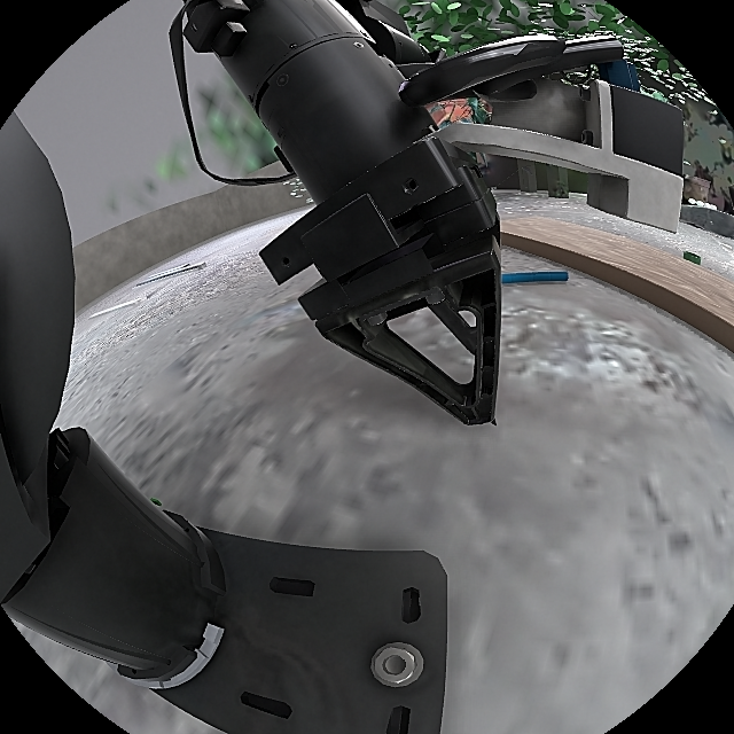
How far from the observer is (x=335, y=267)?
7.6cm

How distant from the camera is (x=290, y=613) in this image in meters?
0.06

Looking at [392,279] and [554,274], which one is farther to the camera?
[554,274]

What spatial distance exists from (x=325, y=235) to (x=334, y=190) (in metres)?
0.03

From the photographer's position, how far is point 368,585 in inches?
2.72

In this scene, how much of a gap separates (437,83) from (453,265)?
47 mm

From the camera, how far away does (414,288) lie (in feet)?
0.25

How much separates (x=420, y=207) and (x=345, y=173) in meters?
0.03

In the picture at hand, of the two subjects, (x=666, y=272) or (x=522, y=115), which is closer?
(x=522, y=115)

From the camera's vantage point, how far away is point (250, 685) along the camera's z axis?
44 millimetres

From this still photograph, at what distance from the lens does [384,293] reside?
0.273 ft

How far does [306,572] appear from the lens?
7.5 cm

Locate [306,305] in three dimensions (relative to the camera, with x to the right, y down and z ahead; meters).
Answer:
(-0.020, -0.020, 0.096)

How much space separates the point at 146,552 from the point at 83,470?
26 millimetres

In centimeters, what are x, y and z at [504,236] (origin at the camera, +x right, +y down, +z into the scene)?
(19.3, -18.3, 36.7)

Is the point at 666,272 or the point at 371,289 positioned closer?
the point at 371,289

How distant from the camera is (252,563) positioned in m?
0.08
